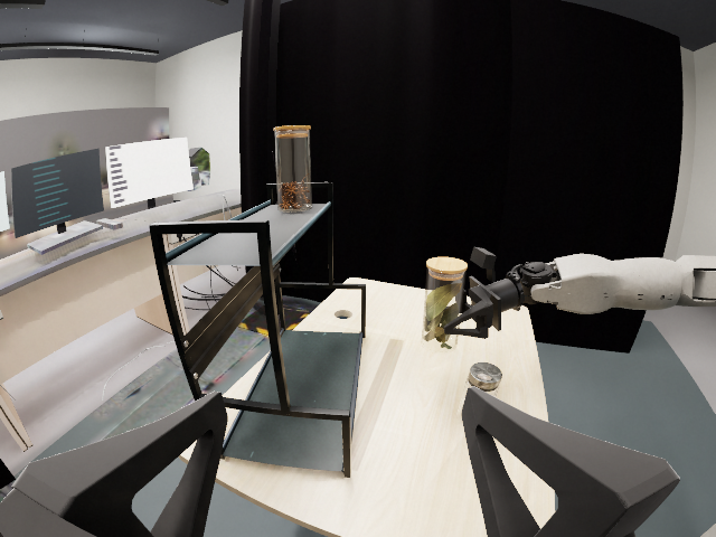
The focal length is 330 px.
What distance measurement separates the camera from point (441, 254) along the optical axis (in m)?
1.733

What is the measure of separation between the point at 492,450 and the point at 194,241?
385mm

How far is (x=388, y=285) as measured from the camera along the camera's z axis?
1.050 m

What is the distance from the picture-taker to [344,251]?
6.216 ft

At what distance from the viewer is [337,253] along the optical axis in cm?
191.1

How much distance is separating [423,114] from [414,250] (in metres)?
0.720

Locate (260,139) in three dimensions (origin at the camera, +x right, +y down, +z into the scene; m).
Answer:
(-0.555, -0.732, 1.687)

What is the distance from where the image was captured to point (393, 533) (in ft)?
1.047

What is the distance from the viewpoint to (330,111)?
1631mm

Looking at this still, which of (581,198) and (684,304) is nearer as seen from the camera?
(684,304)

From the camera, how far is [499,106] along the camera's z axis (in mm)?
1430

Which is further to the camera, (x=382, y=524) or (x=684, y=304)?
(x=684, y=304)

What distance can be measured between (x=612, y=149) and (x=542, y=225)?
0.615 m

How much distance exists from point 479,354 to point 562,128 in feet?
4.595

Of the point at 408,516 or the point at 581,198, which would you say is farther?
the point at 581,198

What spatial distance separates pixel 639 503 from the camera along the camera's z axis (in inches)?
1.18

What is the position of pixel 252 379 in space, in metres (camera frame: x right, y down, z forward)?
(-0.212, 0.223, 0.602)

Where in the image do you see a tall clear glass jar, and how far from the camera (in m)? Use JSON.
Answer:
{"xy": [443, 294], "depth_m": 0.500}
